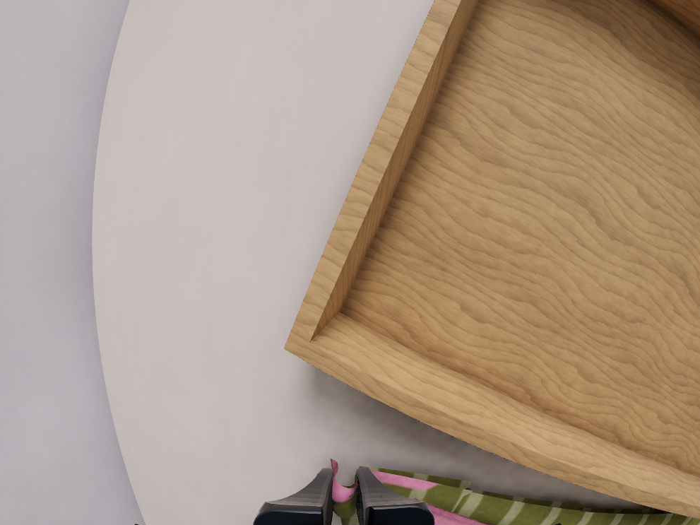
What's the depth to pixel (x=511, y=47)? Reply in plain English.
In camera coordinates, pixel (x=511, y=47) has a depth of 11.2 cm.

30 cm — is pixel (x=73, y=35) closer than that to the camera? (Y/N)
Y

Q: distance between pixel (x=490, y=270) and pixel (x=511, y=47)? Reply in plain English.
The distance from pixel (x=490, y=270) to pixel (x=511, y=47) is 9.3 cm.

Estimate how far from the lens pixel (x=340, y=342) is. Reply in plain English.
Pixel (x=340, y=342) is at a depth of 12.9 cm.

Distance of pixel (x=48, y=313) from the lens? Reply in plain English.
The z-distance from the camera to pixel (x=48, y=313) is 17.4 cm.

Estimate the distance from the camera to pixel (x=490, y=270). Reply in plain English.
Pixel (x=490, y=270) appears at a camera distance of 13.2 cm.

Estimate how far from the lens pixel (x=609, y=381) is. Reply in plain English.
The camera depth at pixel (x=609, y=381) is 12.3 cm.

